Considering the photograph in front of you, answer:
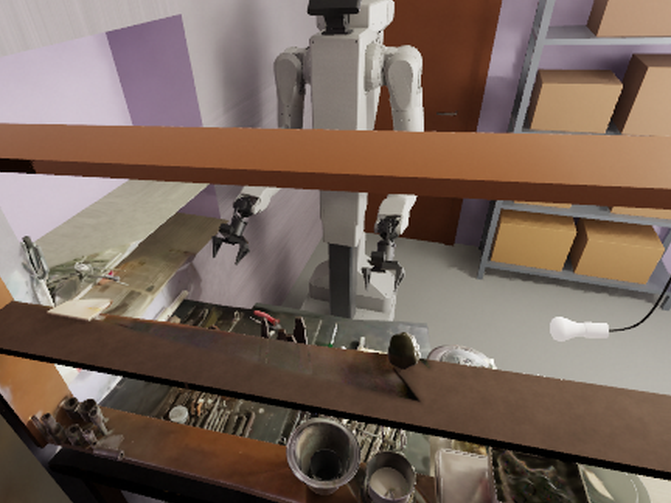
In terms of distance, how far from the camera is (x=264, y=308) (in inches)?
62.74

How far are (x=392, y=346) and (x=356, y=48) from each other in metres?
1.103

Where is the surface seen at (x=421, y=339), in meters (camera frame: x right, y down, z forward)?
(0.289, 0.302, 1.466)

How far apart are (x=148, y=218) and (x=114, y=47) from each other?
2.217ft

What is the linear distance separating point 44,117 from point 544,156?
1.492 metres

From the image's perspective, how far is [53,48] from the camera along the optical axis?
4.288 feet

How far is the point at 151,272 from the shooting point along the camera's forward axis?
4.948 ft

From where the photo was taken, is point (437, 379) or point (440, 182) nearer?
point (440, 182)

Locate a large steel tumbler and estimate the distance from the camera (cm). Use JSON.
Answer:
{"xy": [340, 433], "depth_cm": 95.3}

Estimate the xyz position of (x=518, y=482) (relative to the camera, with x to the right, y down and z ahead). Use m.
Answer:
(0.344, 0.440, 0.825)

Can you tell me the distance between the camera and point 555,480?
83.9 centimetres

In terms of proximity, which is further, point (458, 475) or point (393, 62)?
point (393, 62)

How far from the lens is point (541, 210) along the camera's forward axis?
264.0 centimetres

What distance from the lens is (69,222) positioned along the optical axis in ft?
4.680

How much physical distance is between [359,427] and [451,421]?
584 millimetres

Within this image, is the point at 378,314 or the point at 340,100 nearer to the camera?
the point at 340,100

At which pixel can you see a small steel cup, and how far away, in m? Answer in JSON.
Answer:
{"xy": [379, 458], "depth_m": 0.915}

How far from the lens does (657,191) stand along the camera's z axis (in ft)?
1.425

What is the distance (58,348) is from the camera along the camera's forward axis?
0.768m
